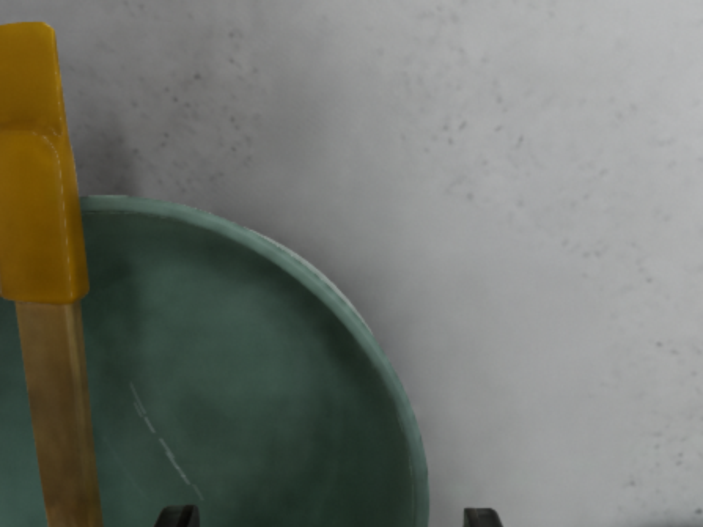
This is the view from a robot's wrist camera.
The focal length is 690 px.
range delta the surface at (414, 307) minus the orange spatula at (2, 114): 9.1 centimetres.
the surface at (356, 263) observed depth: 26.2 centimetres.
measured distance the orange spatula at (2, 114) to the surface at (529, 294): 18.0 centimetres.
measured distance the surface at (103, 439) to the surface at (356, 263): 12.3 centimetres.
depth to the surface at (688, 117): 22.8 centimetres.
front-most of the surface at (497, 41), the surface at (103, 439): The surface at (497, 41).
distance from the surface at (497, 41) to the surface at (431, 87): 2.6 centimetres.
the surface at (529, 294) camera range: 25.3 centimetres.
